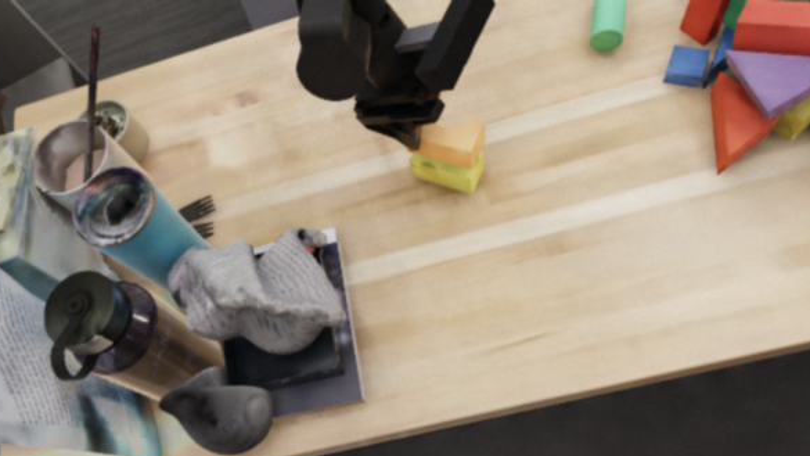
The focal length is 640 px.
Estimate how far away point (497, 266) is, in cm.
70.8
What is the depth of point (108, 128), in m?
0.842
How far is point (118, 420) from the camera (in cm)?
65.1
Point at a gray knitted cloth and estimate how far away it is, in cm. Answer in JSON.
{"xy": [290, 316], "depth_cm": 60.5}
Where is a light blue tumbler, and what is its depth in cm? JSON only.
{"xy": [165, 239], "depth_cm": 65.3}
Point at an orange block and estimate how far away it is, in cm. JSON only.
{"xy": [460, 153], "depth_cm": 67.1}
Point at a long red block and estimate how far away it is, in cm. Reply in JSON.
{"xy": [802, 24], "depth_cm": 59.6}
